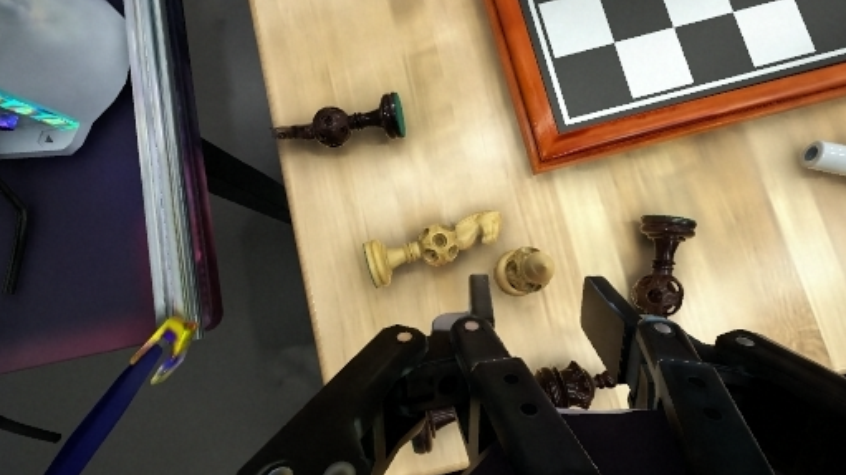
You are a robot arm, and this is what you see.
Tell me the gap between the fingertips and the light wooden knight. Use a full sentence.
From the end effector fingertips to the light wooden knight it is 99 mm.

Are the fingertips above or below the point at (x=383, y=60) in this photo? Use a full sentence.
The fingertips appear below the point at (x=383, y=60) in the photo.

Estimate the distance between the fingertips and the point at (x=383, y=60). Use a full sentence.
The point at (x=383, y=60) sits 216 mm from the gripper's fingertips.

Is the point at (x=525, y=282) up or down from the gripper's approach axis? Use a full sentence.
In the tool frame, the vertical direction toward the point at (x=525, y=282) is down.

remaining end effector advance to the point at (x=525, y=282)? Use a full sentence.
Depth-wise, along the approach, the point at (x=525, y=282) lies in front of the fingers by 54 mm.

